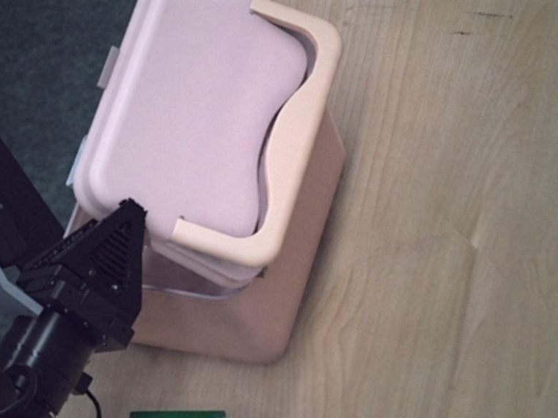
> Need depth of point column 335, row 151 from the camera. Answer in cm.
Around 160 centimetres.
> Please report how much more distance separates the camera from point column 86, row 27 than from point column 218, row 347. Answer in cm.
Looks like 100 centimetres.
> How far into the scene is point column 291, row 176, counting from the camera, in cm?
Maybe 142 centimetres.
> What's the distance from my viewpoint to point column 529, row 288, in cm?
It's roughly 154 centimetres from the lens.
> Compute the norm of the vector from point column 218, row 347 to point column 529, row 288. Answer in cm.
I get 24 centimetres.
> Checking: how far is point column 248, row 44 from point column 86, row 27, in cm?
The distance is about 111 centimetres.
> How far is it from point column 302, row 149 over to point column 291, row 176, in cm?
~2 centimetres
